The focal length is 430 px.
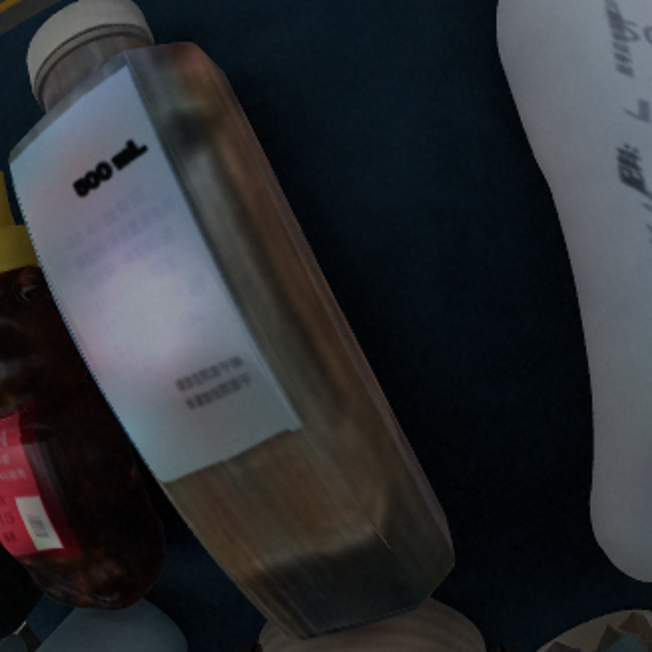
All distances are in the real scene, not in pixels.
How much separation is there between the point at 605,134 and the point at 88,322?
121 millimetres

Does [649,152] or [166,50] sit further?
[166,50]

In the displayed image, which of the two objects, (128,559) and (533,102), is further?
(128,559)

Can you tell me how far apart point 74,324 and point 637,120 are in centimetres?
13.1

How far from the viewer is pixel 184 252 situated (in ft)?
0.28

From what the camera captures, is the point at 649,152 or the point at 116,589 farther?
the point at 116,589

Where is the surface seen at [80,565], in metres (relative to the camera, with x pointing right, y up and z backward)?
(-0.088, -0.079, -0.117)

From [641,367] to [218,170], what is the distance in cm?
10.7

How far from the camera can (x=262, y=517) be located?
9.6cm

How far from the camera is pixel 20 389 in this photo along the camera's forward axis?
4.45 inches

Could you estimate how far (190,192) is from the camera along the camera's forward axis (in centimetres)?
8.4

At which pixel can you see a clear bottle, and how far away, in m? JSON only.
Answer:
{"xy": [298, 471], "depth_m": 0.092}

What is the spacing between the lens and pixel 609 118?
0.07 m

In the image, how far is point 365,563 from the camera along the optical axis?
0.10 metres

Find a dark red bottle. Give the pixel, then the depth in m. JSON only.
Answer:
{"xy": [6, 324], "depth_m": 0.111}

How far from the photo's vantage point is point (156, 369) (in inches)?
3.60

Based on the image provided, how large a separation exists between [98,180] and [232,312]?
1.76 inches

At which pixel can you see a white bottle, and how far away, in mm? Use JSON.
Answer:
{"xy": [643, 130], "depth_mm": 63}

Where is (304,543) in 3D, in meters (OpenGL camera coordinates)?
(-0.007, -0.053, -0.096)

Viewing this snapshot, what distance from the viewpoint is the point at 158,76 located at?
0.08 metres
